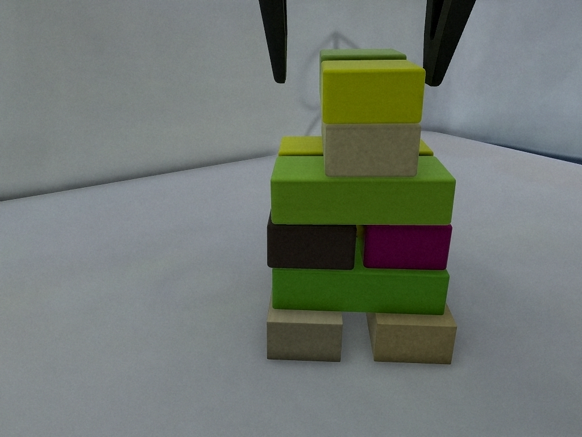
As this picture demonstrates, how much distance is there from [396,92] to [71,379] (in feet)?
0.43

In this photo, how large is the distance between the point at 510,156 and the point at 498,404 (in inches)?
12.17

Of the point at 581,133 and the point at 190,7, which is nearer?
the point at 190,7

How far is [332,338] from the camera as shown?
15.9 centimetres

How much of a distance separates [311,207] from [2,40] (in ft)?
0.76

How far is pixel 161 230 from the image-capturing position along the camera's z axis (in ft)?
0.85

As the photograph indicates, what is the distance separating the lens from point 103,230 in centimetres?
25.9

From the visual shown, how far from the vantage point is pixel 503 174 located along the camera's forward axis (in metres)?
0.36

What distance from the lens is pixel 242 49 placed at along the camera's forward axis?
0.36 metres

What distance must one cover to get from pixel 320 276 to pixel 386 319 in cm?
2.6

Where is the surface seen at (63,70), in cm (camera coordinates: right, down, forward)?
(-13.7, -8.9, 29.8)

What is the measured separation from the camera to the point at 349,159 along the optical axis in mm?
144

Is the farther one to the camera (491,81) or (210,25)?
(491,81)

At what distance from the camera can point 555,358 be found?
0.17 m

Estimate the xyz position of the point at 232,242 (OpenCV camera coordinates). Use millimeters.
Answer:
(-29, 12, 247)

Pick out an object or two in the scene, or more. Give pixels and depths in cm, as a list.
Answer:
- long light green block (334, 205): 14.9 cm
- plain wooden block (383, 149): 14.3 cm
- small yellow block (361, 87): 13.6 cm

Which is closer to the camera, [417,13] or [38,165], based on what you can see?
[38,165]

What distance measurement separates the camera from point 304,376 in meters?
0.16
